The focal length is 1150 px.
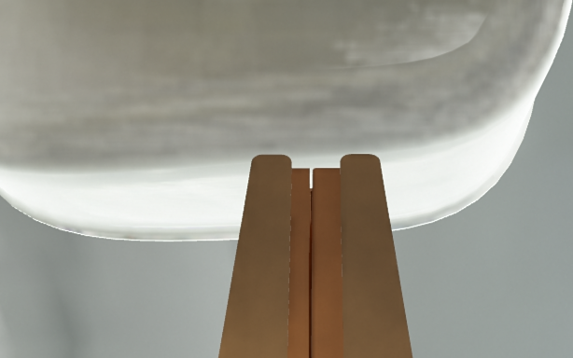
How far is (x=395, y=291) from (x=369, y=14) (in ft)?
0.25

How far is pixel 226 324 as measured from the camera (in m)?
0.11

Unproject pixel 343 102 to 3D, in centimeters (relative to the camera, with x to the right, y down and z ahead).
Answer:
(0.9, -1.2, 17.7)

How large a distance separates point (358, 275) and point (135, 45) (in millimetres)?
78

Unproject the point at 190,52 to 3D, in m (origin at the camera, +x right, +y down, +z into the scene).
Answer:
(-0.015, -0.020, 0.178)

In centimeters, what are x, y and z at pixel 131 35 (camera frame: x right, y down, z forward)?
(-2.4, -2.2, 17.9)

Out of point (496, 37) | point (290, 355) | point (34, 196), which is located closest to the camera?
point (290, 355)

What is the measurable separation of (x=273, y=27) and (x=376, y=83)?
1.8 centimetres

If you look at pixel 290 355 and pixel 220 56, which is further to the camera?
pixel 220 56

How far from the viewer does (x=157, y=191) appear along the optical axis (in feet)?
0.67

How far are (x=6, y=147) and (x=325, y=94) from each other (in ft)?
0.17

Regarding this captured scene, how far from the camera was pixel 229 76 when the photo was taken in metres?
0.18

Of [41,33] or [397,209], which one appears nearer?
[41,33]

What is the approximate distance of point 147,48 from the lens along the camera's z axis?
0.18m

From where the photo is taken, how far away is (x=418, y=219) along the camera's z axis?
0.25 metres

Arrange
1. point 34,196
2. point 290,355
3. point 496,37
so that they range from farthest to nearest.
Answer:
point 34,196 > point 496,37 > point 290,355

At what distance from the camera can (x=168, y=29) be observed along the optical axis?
17.9 cm

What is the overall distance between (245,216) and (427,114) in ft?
0.22

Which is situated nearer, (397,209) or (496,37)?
(496,37)

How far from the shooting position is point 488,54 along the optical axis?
6.96 inches

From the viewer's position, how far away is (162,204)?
218 mm

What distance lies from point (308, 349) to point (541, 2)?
0.09 meters

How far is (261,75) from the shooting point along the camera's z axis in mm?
177
